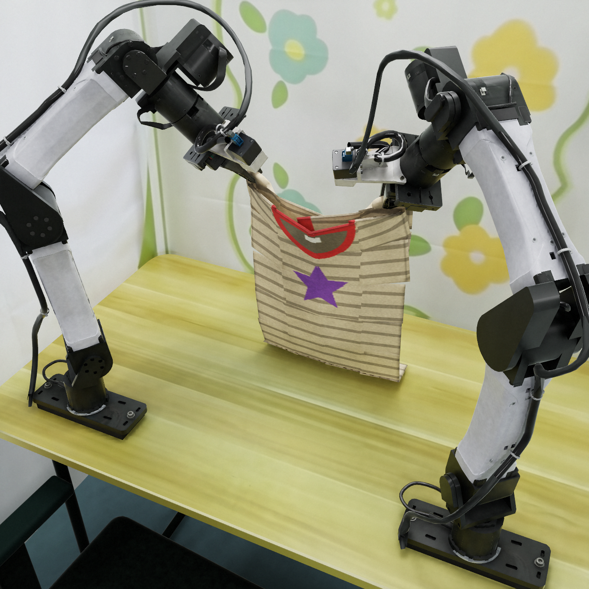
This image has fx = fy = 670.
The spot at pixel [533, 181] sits 26 inches from the camera.
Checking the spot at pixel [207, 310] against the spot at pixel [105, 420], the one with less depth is the spot at pixel [105, 420].
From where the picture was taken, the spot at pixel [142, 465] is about 42 inches away.
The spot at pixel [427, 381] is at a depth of 49 inches.
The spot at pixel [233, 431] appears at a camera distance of 45 inches.
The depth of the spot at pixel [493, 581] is 36 inches.
